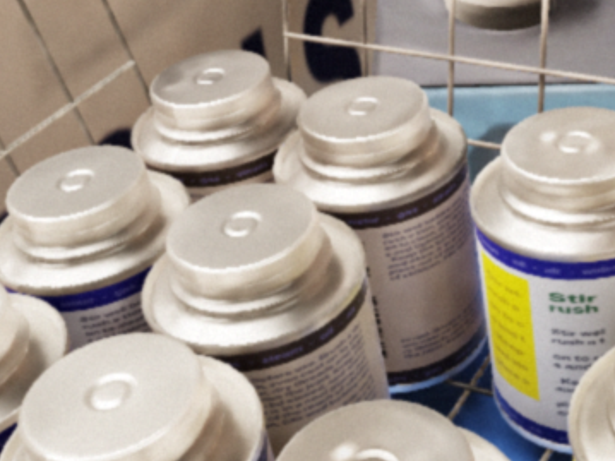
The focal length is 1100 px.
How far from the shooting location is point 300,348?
30.7 centimetres

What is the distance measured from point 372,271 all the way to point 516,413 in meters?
0.067

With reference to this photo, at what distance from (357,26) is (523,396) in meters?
1.047

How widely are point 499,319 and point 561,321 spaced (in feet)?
0.082

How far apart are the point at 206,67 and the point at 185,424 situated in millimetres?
182

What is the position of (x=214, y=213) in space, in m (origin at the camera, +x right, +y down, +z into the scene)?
(-0.027, -0.005, 0.326)

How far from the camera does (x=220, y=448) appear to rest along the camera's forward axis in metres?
0.272

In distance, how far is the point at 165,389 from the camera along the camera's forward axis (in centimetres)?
26.7

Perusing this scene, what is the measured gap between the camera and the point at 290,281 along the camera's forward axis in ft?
1.016

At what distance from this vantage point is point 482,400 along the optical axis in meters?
0.417

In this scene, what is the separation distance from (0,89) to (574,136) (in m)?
0.715

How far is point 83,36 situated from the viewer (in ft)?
3.290

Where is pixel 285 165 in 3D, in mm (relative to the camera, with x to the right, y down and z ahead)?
(-8, -22, 381)

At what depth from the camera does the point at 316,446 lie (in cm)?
24.2

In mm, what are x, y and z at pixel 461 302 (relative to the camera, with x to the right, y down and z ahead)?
(54, 25, 382)

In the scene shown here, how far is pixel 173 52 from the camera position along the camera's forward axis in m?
1.104

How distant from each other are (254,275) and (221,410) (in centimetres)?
4.2

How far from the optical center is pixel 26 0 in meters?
0.940
